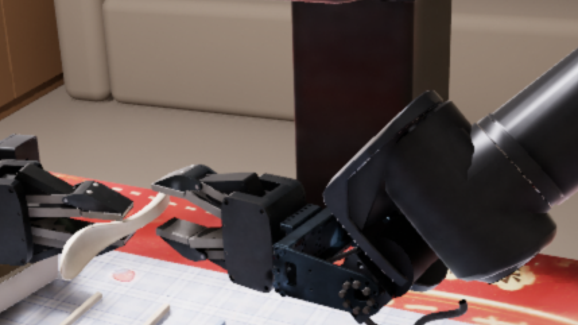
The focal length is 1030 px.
Question: Work out how far the beige spoon near (104, 233) is from the camera's viewpoint. Roughly is fine.
Answer: 0.86 meters.

Question: Estimate, in the real 3D scene, the distance from the spot at pixel (408, 301) to the beige spoon near (104, 233). Roughly is fine.
Answer: 0.34 meters.

Question: Let me know the depth of the spot at pixel (134, 246). Roughly is fine.
Answer: 1.16 meters.

Question: How far is the spot at pixel (386, 262) from me, looking through this camera? Roughly is fine.
Answer: 0.74 meters.

